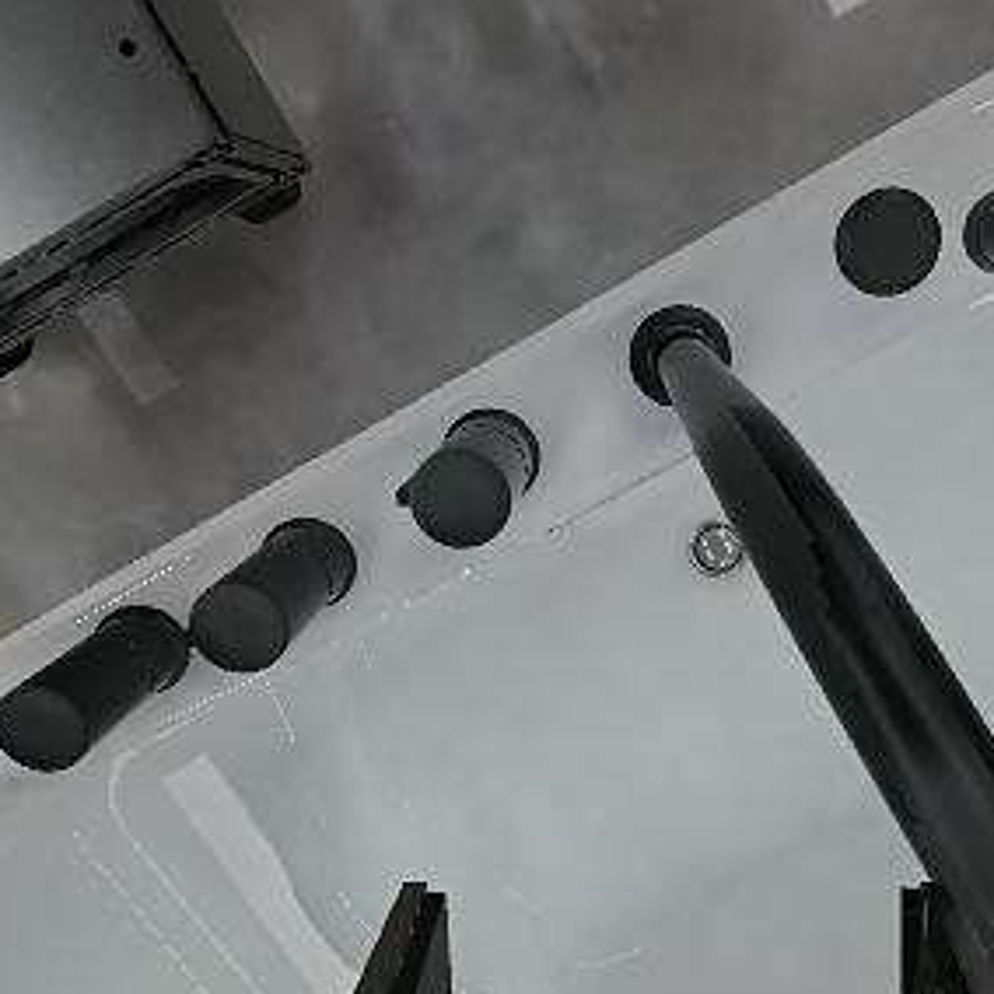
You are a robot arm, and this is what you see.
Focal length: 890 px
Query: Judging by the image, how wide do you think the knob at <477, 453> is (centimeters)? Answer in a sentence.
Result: A grasp on the knob at <477, 453> requires a jaw opening of about 4 cm.
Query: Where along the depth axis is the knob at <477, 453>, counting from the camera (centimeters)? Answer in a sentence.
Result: The distance from the camera to the knob at <477, 453> is 33 cm.
